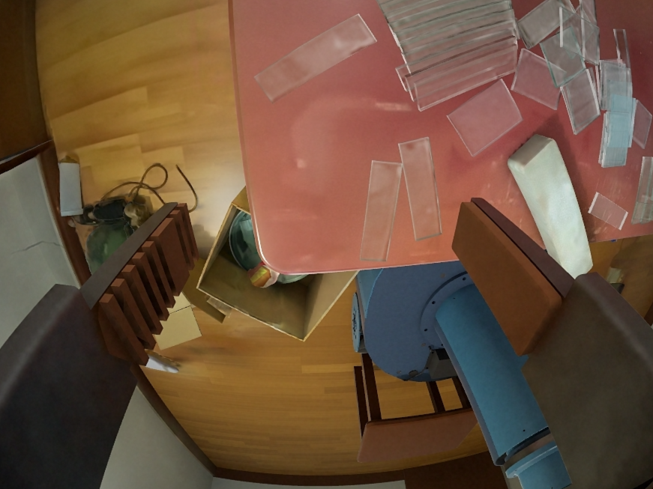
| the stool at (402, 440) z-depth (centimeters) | 71 |
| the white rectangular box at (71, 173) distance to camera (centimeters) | 70 |
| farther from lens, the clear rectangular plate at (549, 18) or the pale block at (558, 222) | pale block |
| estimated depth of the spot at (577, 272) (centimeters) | 26 |
